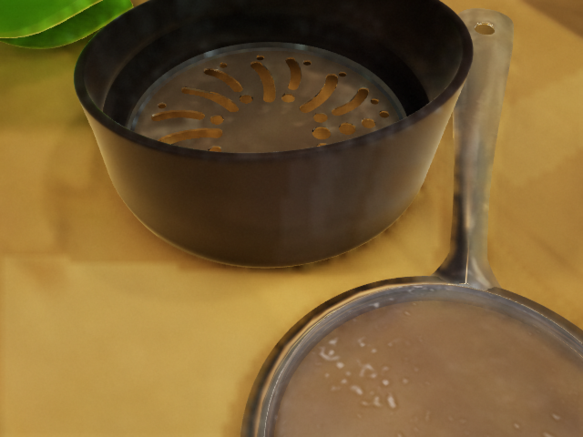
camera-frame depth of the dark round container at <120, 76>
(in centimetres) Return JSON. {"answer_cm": 16.7}
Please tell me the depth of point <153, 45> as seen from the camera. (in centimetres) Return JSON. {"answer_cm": 17.5}
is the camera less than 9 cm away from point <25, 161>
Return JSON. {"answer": false}
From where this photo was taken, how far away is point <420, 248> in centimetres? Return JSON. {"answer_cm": 14.8}
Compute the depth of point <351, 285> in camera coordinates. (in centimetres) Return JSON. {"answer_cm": 14.2}
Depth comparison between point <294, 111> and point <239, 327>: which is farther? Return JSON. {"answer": "point <294, 111>"}
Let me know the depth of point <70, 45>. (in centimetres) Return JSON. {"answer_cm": 19.6}
